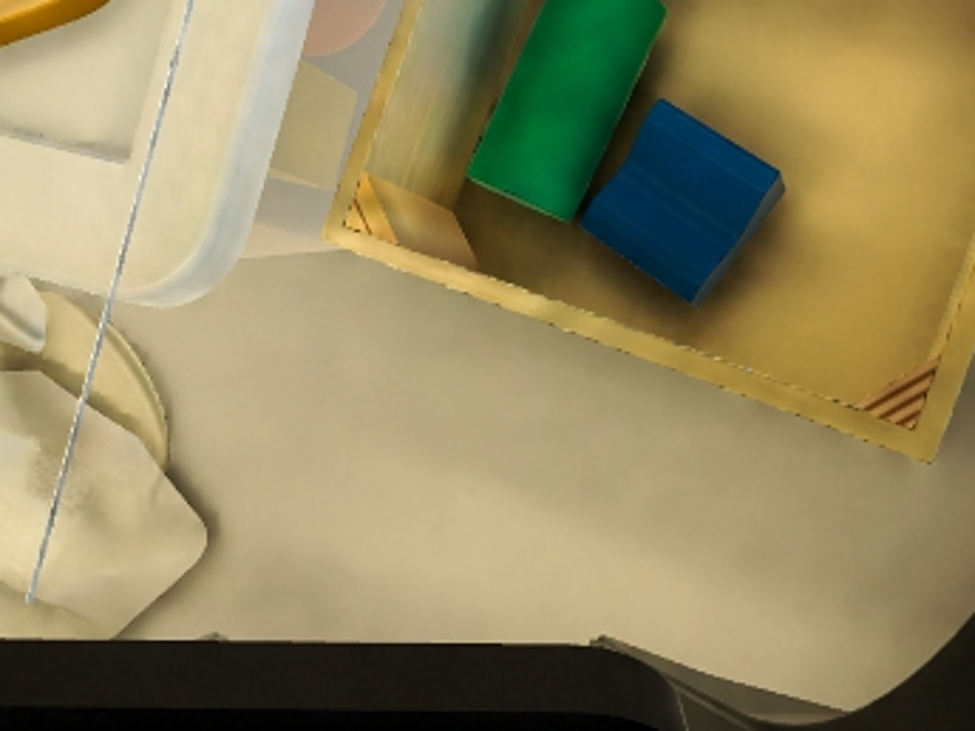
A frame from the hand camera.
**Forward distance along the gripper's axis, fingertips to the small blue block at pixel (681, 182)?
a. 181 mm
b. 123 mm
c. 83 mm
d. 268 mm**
b. 123 mm

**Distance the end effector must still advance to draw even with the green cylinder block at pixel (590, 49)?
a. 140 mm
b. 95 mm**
a. 140 mm

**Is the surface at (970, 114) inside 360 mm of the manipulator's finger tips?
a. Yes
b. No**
a. Yes

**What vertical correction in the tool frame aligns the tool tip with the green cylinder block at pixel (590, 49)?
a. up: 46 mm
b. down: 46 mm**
a. up: 46 mm

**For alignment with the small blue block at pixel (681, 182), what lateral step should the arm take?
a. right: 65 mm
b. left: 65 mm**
a. right: 65 mm

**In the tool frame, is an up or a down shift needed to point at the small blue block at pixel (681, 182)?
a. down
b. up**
b. up

